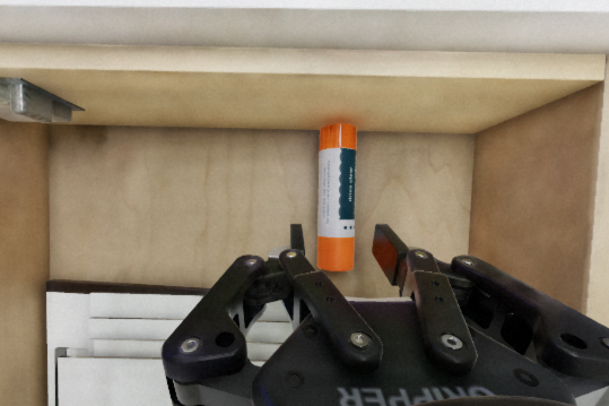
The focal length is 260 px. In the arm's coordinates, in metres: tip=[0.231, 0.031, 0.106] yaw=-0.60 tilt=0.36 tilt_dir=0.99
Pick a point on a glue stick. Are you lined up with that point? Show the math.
Glue stick: pixel (332, 141)
Spot straight below the gripper: (333, 234)
Offset right in the image ≈ -0.002 m
Offset up in the image ≈ 0.064 m
Image right, in the arm's axes = (cos(yaw), sin(yaw)) = (cos(-0.60), sin(-0.60)) = (0.825, -0.565)
Image up, in the arm's axes = (-sin(yaw), cos(yaw)) = (0.565, 0.825)
Move = offset right × image right + offset up × image up = -0.002 × (0.825, -0.565) + 0.064 × (0.565, 0.825) = (0.035, 0.054) m
Goal = tip + move = (0.231, 0.031) + (0.035, 0.054) = (0.266, 0.085) m
Distance to move = √(0.035² + 0.054²) = 0.064 m
Lined up (within 0.02 m)? 0.064 ≥ 0.02, so no
